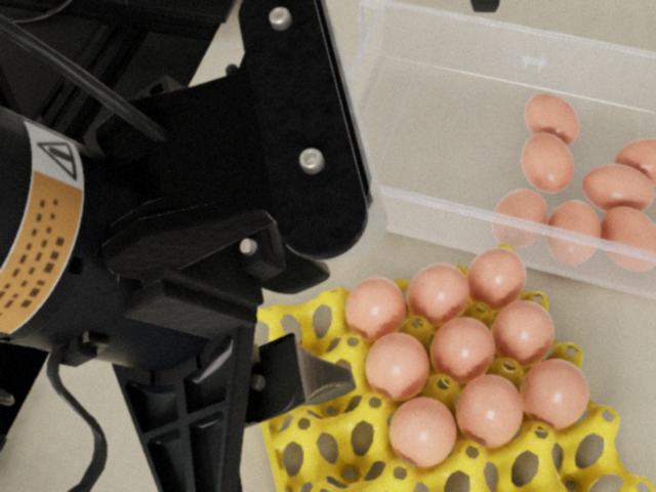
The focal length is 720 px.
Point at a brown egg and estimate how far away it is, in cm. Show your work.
Pixel: (441, 296)
Opposite edges: (411, 280), (466, 306)
Apparent size = √((466 - 411)² + (306 - 280)²) = 61 px
Actual size ≈ 4.2 cm
Distance = focal length × actual size / apparent size = 720 × 4.2 / 61 = 49.6 cm
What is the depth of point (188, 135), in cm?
18.1
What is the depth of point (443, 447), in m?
0.441
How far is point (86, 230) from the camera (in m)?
0.175
